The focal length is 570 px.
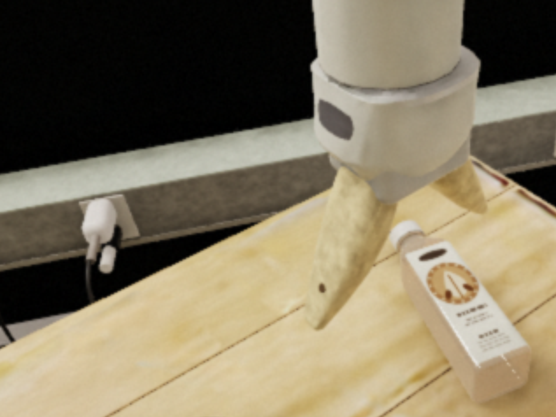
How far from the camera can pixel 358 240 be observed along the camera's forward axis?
338mm

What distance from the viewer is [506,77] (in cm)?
99.2

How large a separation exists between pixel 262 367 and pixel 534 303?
0.28 metres

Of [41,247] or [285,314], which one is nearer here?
[285,314]

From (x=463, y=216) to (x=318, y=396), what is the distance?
29.2 cm

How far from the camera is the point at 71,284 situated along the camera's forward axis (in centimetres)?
121.0

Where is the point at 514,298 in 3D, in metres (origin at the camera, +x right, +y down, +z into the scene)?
(0.249, 0.094, 0.587)

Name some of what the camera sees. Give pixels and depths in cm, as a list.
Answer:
- white charger (93,233): 86.0 cm
- bottle (488,358): 47.9 cm

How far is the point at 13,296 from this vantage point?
1215 mm

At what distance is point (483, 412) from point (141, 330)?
35.9cm

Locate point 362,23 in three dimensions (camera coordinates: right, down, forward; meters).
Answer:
(0.040, -0.089, 0.263)

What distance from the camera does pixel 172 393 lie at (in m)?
0.58

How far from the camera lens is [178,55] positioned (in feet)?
3.00

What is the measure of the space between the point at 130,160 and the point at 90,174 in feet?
0.22

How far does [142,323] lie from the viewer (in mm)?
651

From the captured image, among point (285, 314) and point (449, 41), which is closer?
point (449, 41)

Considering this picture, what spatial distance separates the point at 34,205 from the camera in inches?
35.86
